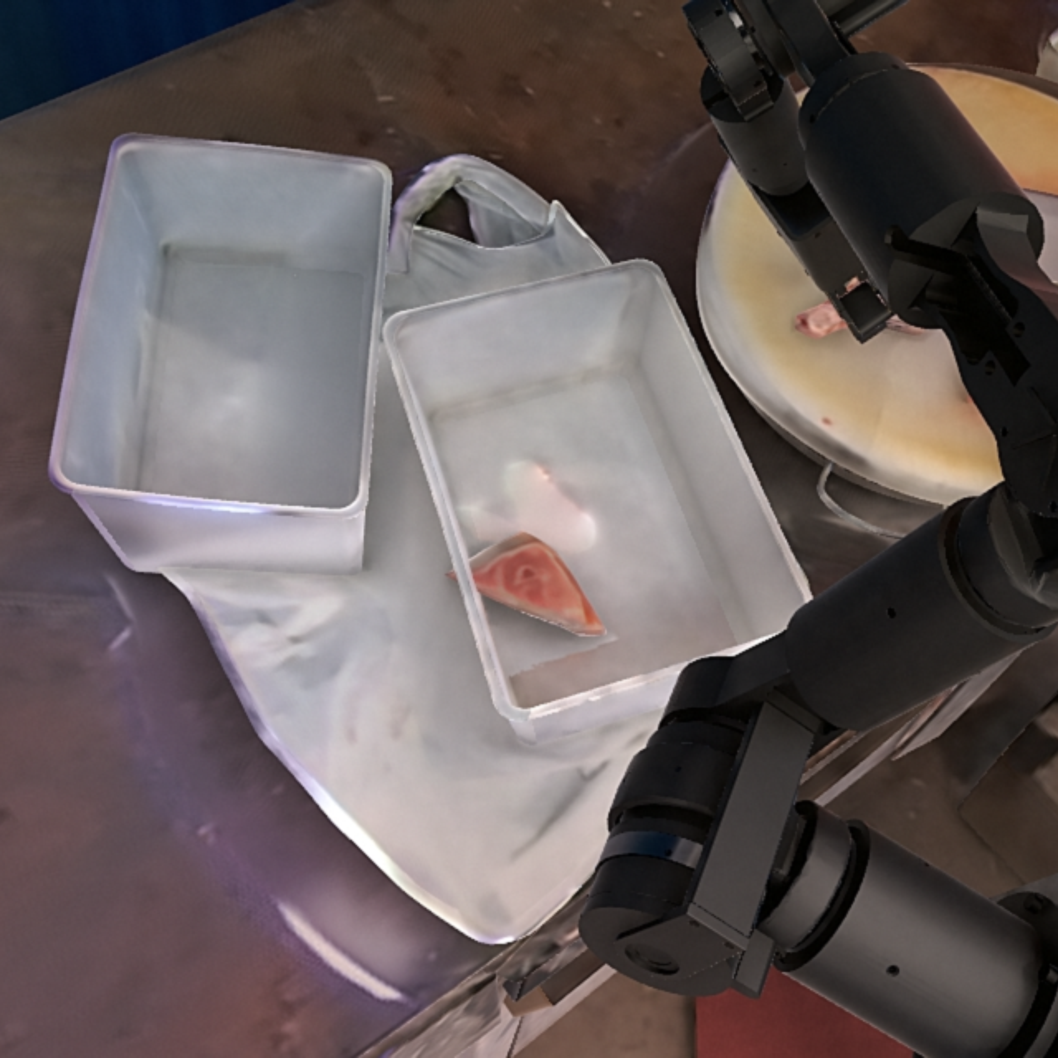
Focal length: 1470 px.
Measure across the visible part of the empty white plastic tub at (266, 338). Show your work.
True span ≈ 20.9 cm
Edge pixels: (67, 345), (376, 374)
Span in pixels = sqrt((376 - 67)^2 + (374 - 345)^2) = 310 px
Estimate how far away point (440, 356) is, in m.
1.110
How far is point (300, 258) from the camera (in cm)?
120.3
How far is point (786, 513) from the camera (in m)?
1.158
